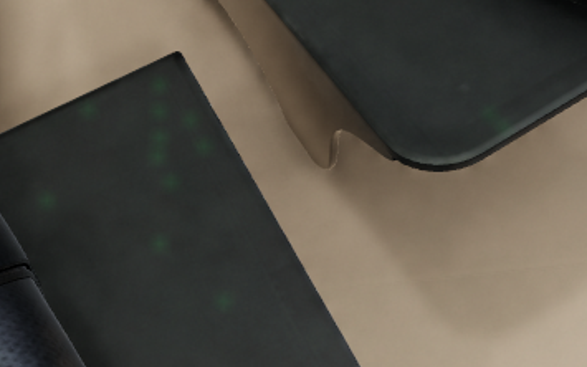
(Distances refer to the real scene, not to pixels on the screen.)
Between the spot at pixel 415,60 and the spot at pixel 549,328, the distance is 13.7 centimetres.
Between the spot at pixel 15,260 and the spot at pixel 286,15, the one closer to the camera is the spot at pixel 15,260.
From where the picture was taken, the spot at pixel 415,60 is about 35.4 centimetres away.
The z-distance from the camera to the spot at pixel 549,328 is 43.5 centimetres.
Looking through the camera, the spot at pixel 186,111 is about 40.4 centimetres away.
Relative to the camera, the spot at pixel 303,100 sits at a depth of 41.9 centimetres.
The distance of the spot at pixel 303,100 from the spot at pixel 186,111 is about 4.4 centimetres.
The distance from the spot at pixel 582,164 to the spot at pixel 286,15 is 15.3 centimetres.
